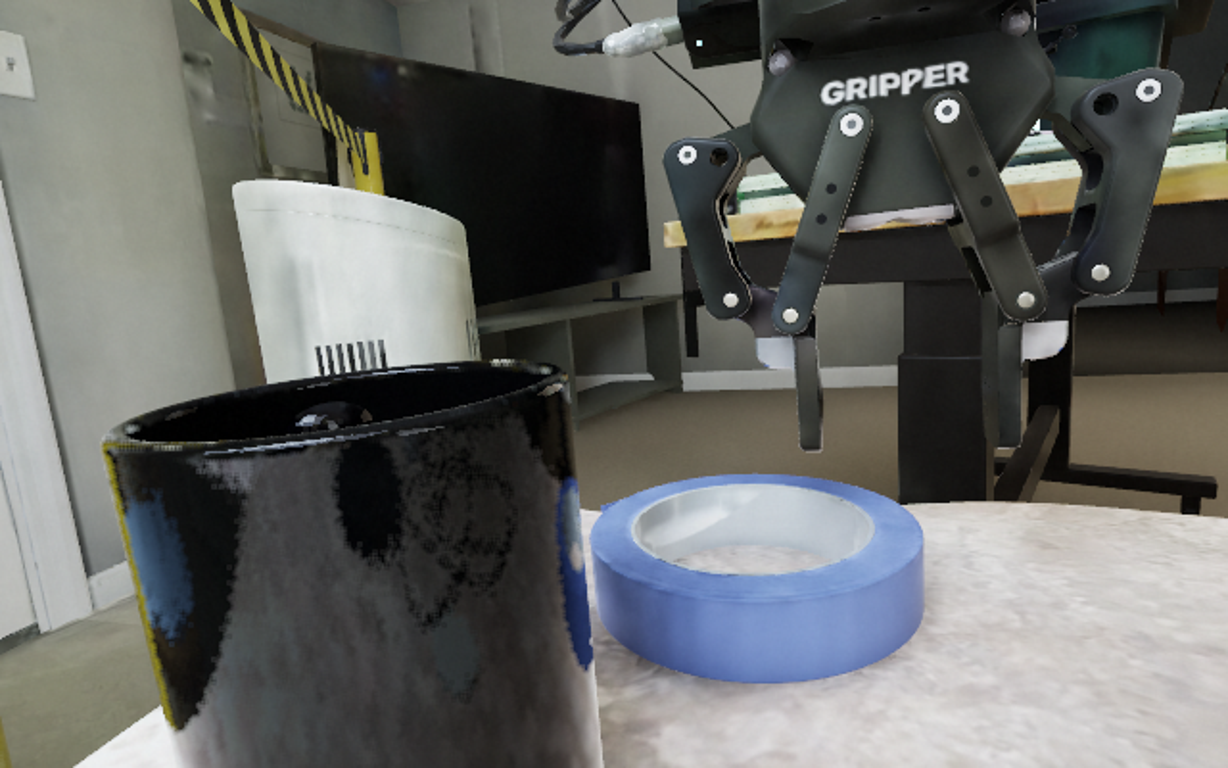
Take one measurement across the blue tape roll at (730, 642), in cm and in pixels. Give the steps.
True size ≈ 9.8 cm
Edges: (593, 578), (924, 578)
Size in pixels = 924 - 593 = 331 px
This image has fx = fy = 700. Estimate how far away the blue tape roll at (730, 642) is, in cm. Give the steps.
Depth = focal length · true size / size in pixels = 700 · 9.8 / 331 = 20.7 cm
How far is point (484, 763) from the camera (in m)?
0.113
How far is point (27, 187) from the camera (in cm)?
145.6
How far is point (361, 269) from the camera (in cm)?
49.5
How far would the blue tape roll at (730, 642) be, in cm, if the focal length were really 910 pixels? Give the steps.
Depth = focal length · true size / size in pixels = 910 · 9.8 / 331 = 26.9 cm
